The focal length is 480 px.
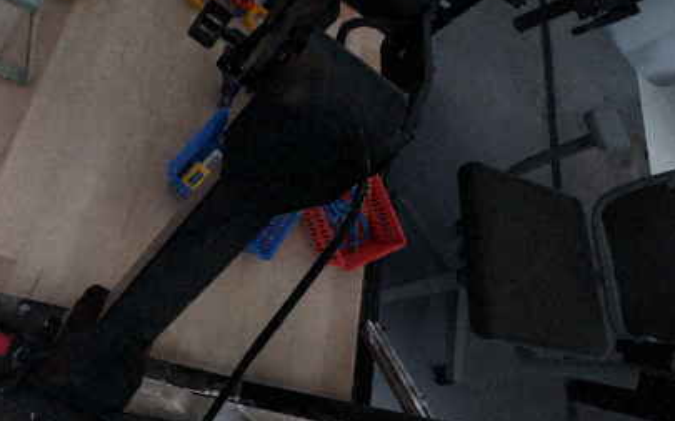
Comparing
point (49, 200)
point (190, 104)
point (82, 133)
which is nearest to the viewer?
point (49, 200)

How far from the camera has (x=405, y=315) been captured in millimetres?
1821

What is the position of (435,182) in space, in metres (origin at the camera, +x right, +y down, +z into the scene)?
(0.362, -0.121, 2.093)

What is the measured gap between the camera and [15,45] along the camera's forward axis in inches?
18.32

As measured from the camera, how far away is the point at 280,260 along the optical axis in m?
0.610

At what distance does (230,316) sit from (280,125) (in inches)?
15.07

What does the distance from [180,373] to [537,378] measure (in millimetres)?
1947

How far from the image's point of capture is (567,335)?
147.2 centimetres

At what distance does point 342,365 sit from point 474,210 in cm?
89.0

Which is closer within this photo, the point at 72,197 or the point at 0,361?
the point at 0,361

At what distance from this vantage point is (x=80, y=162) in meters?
0.482

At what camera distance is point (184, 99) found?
580 millimetres

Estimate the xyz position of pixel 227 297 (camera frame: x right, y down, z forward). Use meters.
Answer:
(-0.135, 0.101, 0.554)

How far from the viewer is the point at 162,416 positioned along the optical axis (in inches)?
18.85

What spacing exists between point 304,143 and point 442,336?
5.834ft

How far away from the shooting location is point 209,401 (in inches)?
20.18

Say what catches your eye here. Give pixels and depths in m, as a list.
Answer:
- blue basket (202, 145): 0.574 m

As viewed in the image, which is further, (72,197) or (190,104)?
(190,104)
